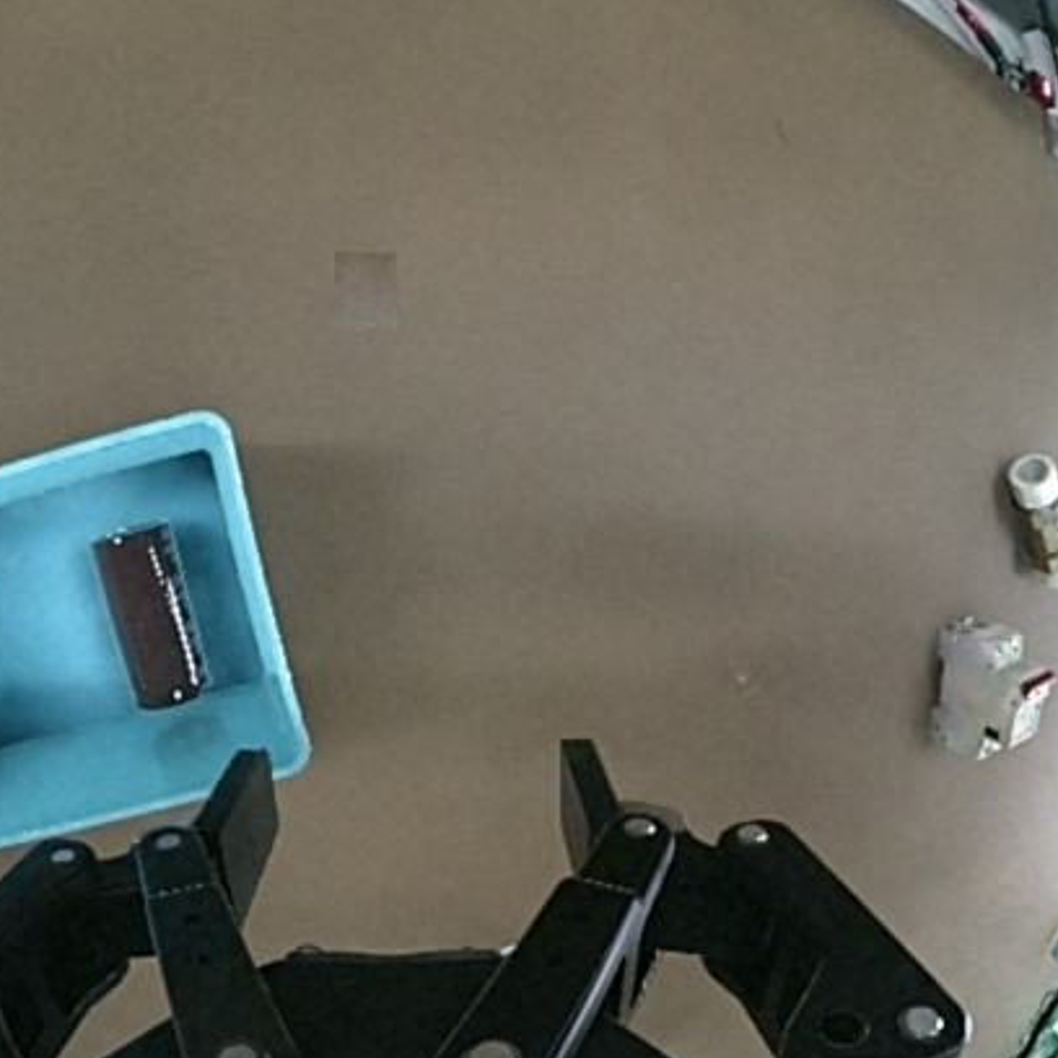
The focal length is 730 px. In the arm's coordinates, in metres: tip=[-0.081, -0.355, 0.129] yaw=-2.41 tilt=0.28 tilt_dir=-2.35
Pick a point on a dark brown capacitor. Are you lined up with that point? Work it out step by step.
Dark brown capacitor: pixel (138, 605)
Spot straight below the gripper: (346, 641)
Offset right in the picture ≈ -0.072 m
Offset up in the picture ≈ 0.029 m
Picture right, in the arm's axes = (cos(yaw), sin(yaw)) = (cos(-2.41), sin(-2.41)) = (-0.744, -0.668)
Picture up, in the arm's axes = (-sin(yaw), cos(yaw)) = (0.668, -0.744)
Move = offset right × picture right + offset up × picture up = -0.072 × (-0.744, -0.668) + 0.029 × (0.668, -0.744) = (0.073, 0.027) m
New position = tip + move = (-0.081, -0.355) + (0.073, 0.027) = (-0.008, -0.328) m
Length of the move = √(0.073² + 0.027²) = 0.078 m
Lined up (within 0.02 m)? 0.078 ≥ 0.02, so no
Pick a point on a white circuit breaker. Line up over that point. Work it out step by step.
White circuit breaker: pixel (994, 701)
Spot straight below the gripper: (346, 641)
Offset right in the picture ≈ 0.360 m
Offset up in the picture ≈ -0.072 m
Picture right, in the arm's axes = (cos(yaw), sin(yaw)) = (cos(-2.41), sin(-2.41)) = (-0.744, -0.668)
Picture up, in the arm's axes = (-sin(yaw), cos(yaw)) = (0.668, -0.744)
Move = offset right × picture right + offset up × picture up = 0.360 × (-0.744, -0.668) + (-0.072) × (0.668, -0.744) = (-0.316, -0.187) m
New position = tip + move = (-0.081, -0.355) + (-0.316, -0.187) = (-0.397, -0.542) m
Length of the move = √((-0.316)² + (-0.187)²) = 0.367 m
Lined up before moving (within 0.02 m)? 0.367 ≥ 0.02, so no
